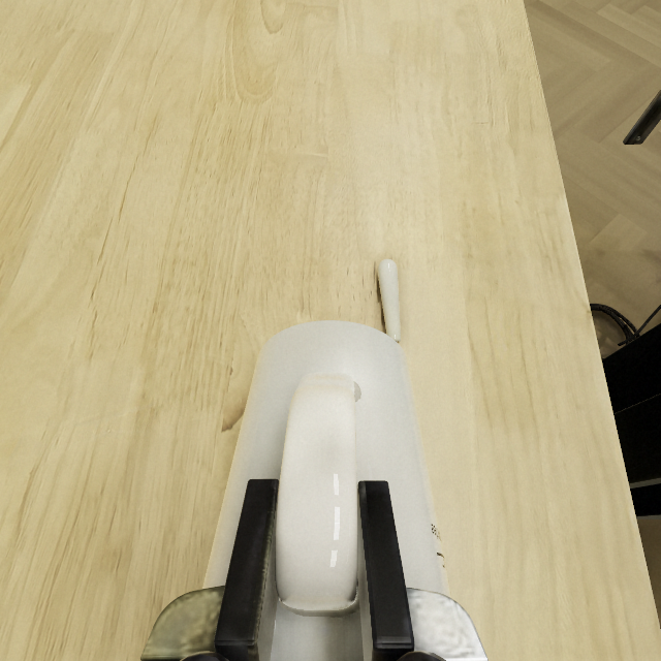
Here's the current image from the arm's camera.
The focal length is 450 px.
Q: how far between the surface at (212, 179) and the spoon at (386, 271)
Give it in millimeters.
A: Approx. 156mm
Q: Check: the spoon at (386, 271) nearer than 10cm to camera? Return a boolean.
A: False
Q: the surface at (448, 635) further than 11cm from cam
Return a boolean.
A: False
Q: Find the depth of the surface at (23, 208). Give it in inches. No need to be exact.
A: Approx. 13in
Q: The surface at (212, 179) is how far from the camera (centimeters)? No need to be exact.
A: Approx. 35cm
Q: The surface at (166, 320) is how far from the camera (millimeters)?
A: Approx. 295mm
